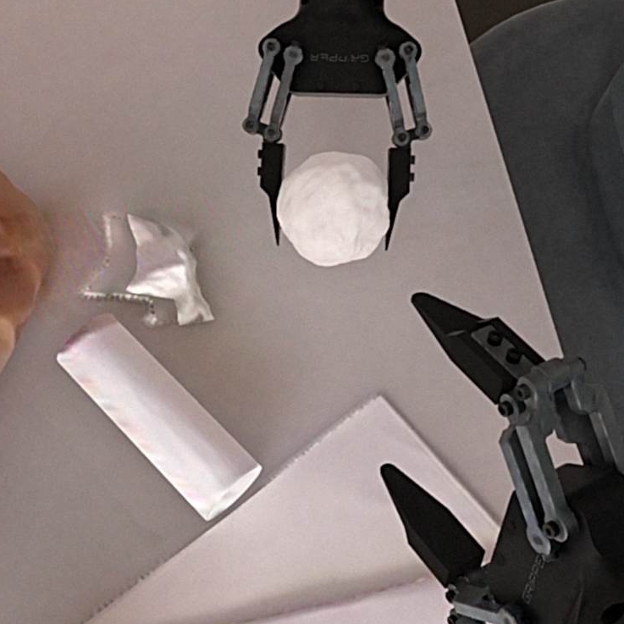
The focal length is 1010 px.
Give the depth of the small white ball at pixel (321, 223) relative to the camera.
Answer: 563 mm
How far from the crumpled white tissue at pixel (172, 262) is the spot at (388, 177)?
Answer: 145 mm
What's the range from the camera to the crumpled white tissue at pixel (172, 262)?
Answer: 622 mm
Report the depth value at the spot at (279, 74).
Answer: 573 mm
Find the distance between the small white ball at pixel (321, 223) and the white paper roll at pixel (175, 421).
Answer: 137 mm
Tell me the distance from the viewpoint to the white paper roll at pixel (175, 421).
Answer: 562 mm
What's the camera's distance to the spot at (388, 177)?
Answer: 580 mm
